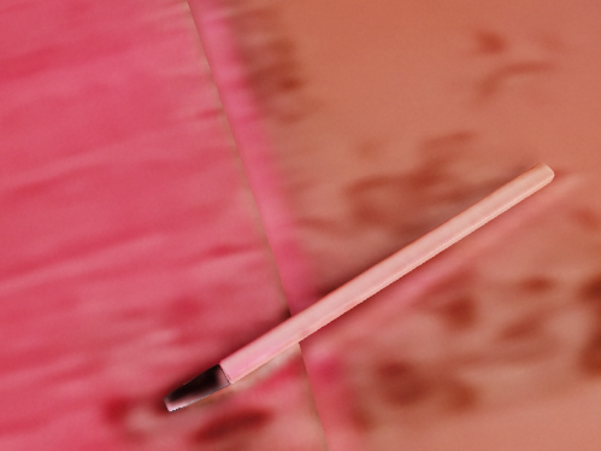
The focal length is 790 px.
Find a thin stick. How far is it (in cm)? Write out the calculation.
Location: (302, 323)
Edge pixels: (167, 409), (550, 167)
Span in pixels = √((550 − 167)² + (409 − 167)²) = 453 px
Physical span ≈ 15.7 cm
Depth = focal length × physical span / span in pixels = 790 × 15.7 / 453 = 27.4 cm
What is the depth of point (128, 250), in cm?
28.4
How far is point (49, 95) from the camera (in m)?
0.326
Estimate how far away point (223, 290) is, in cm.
27.2
